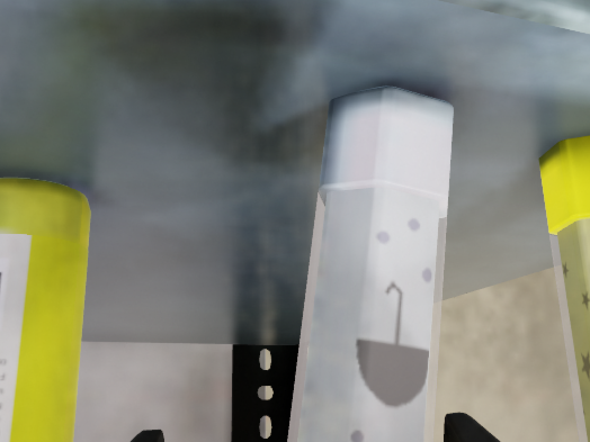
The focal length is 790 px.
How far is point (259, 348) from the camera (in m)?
0.467
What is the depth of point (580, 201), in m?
0.150
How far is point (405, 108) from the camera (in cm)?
12.6
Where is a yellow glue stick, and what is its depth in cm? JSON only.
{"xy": [566, 179], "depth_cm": 15.3}
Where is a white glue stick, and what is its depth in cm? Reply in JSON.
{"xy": [417, 124], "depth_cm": 12.6}
